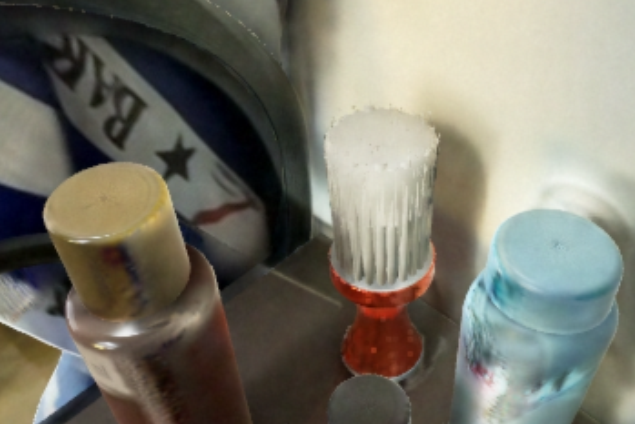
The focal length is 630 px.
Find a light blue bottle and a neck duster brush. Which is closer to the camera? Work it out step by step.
Light blue bottle: pixel (544, 383), depth ≈ 22.7 cm
Neck duster brush: pixel (366, 257), depth ≈ 28.6 cm
Compare the depths: 22.7 < 28.6
Closer: light blue bottle
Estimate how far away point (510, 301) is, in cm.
20.9
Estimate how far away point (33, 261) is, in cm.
28.9
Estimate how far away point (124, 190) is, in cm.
20.5
